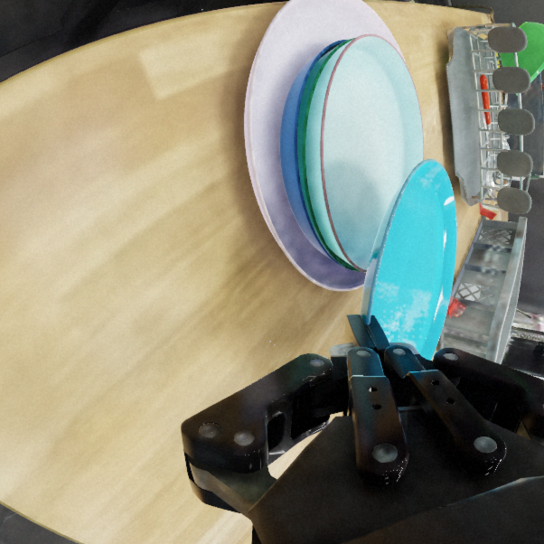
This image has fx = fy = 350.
- Give the lateral move that would center the gripper on the green plate near (303, 122).
- 2.6cm left
- Q: fingertip offset to the blue plate near (303, 221) in gripper frame?
- 2.6cm left / 4.7cm up / 6.6cm forward
- Approach-axis distance from fingertips to the green plate near (303, 122), please.
- 4.6cm
